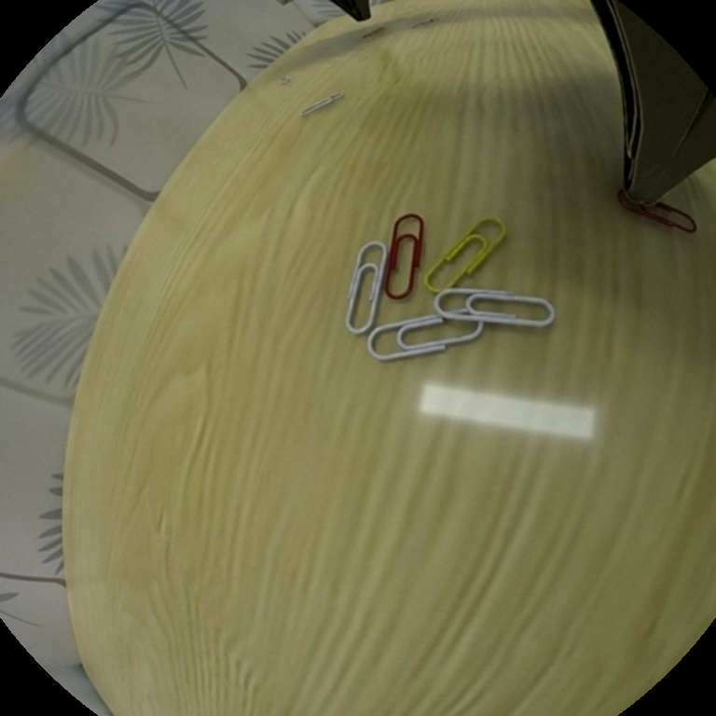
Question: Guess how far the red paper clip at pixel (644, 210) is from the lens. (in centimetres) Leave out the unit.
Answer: 5.0

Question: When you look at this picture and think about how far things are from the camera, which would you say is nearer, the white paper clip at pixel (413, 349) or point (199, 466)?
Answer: white paper clip at pixel (413, 349)

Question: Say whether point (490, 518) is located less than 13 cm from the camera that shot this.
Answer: yes

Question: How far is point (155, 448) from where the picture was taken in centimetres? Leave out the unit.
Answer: 10.6

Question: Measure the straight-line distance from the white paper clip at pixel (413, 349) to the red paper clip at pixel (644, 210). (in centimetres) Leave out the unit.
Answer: 8.0

